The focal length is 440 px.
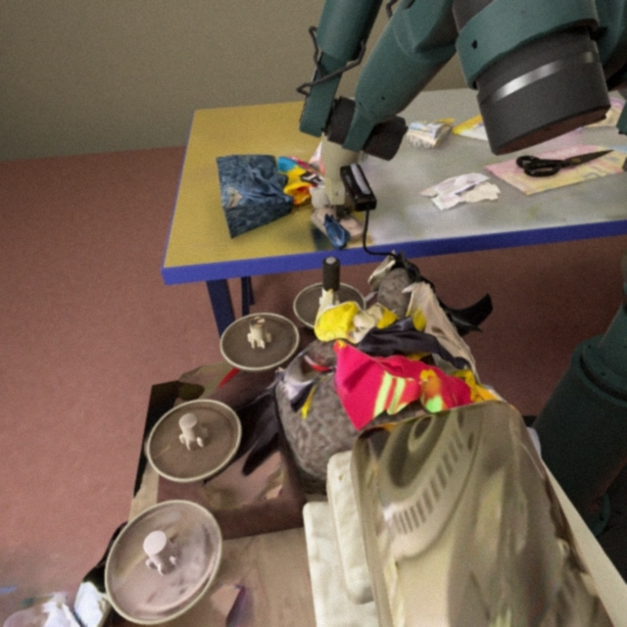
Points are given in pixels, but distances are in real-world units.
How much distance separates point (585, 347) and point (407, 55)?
60.0 centimetres

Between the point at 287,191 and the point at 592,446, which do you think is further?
the point at 287,191

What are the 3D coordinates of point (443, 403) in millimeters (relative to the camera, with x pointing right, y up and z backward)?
(154, -106, -523)

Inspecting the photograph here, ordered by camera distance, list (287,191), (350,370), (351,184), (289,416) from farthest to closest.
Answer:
(287,191) → (351,184) → (289,416) → (350,370)

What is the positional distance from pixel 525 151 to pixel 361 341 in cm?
81.5

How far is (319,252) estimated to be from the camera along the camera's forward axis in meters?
0.810

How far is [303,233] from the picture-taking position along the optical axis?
2.818 feet

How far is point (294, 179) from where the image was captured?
0.973 metres

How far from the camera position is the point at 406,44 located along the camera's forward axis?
15.22 inches

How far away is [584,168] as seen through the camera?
1.020 metres

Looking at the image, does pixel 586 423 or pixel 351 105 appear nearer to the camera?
pixel 351 105

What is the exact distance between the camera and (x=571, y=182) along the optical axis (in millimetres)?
965

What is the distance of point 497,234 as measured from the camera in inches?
32.82

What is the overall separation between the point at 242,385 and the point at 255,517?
192 mm

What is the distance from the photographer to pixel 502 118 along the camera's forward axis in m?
0.289

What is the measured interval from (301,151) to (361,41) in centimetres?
68.3

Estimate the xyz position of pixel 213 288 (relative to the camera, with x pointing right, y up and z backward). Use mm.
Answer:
(-206, 51, -904)
